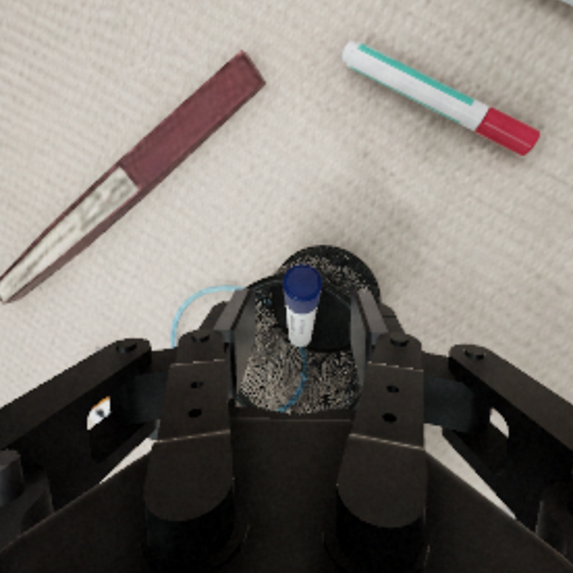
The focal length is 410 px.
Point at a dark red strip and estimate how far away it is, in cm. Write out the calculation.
Pixel: (142, 181)
Opposite edges: (112, 164), (143, 198)
Size in the image = √((143 - 112)² + (198 - 164)²) = 46 px
Real size ≈ 3.6 cm
Distance from the camera = focal length · real size / size in the image = 410 · 3.6 / 46 = 32.1 cm
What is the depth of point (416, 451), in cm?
6.2
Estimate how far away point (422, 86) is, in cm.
25.6
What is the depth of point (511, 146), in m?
0.25
